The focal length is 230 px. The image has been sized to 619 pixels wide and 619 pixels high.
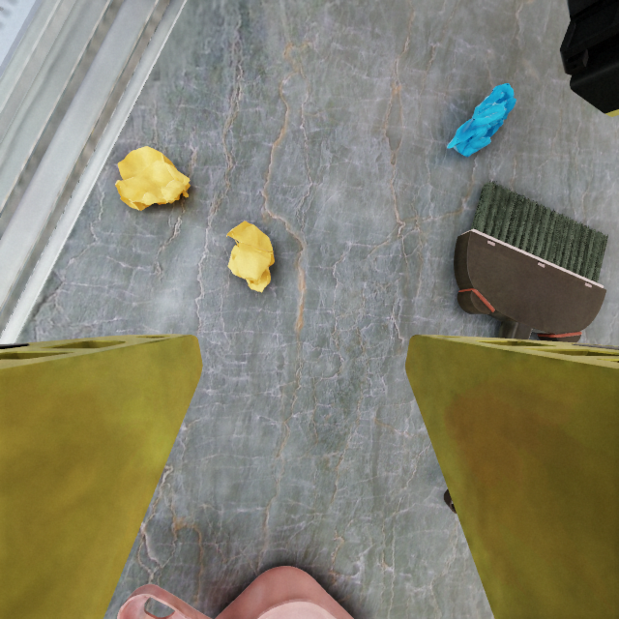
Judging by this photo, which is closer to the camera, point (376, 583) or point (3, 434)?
point (3, 434)

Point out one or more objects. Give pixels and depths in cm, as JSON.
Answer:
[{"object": "blue paper scrap", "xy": [502, 105], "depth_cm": 18.9}, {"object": "dark brown brush", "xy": [552, 269], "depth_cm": 21.5}, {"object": "crumpled paper scrap", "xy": [259, 258], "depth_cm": 17.5}]

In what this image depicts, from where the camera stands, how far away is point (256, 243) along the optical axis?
185 millimetres

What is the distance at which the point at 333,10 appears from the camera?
205 millimetres

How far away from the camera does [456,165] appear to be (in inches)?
8.68

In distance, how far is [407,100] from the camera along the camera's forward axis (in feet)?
0.703

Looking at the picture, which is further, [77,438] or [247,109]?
[247,109]

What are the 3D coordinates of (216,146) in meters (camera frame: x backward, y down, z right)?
(-0.193, -0.135, -0.077)

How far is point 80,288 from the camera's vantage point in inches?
7.10

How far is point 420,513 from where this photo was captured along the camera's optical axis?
0.217m

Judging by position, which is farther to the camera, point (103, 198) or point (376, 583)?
point (376, 583)

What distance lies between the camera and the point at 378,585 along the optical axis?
212 mm

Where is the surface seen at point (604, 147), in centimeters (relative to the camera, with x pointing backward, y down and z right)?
(-24.2, -16.8, 30.6)

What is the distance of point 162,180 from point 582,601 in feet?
0.811

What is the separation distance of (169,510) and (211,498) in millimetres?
33

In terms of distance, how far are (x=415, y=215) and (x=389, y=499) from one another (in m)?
0.263

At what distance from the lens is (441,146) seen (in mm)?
219

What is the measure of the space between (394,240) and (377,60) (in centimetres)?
16.3
